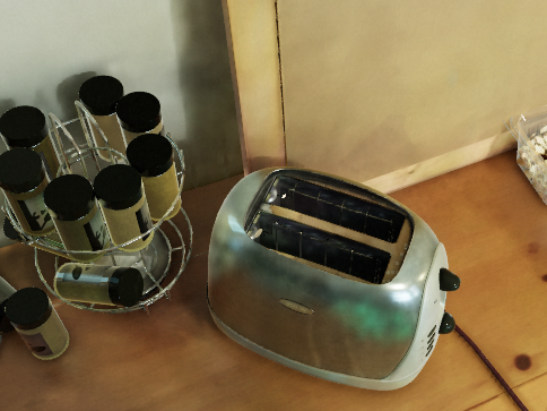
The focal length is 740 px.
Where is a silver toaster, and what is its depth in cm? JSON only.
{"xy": [310, 291], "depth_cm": 71.0}
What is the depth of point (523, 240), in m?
0.96
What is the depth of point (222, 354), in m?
0.85
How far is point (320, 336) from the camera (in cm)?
75.1
